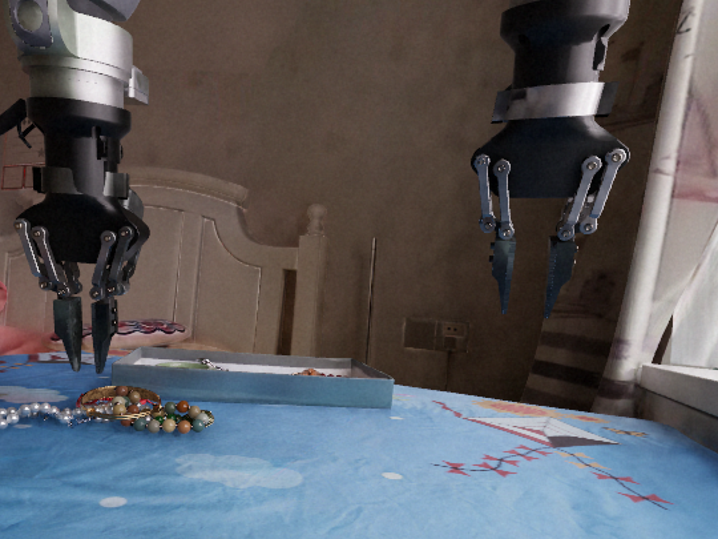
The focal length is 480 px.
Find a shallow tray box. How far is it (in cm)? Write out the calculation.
Pixel: (273, 389)
Edge pixels: (111, 370), (393, 387)
Span in pixels = √((393 - 111)² + (387 - 370)²) = 283 px
Actual span ≈ 29.7 cm
Distance from the camera = focal length · actual span / span in pixels = 480 · 29.7 / 283 = 50.4 cm
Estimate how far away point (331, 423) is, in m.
0.446
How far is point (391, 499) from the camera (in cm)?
27.8
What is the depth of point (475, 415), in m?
0.533
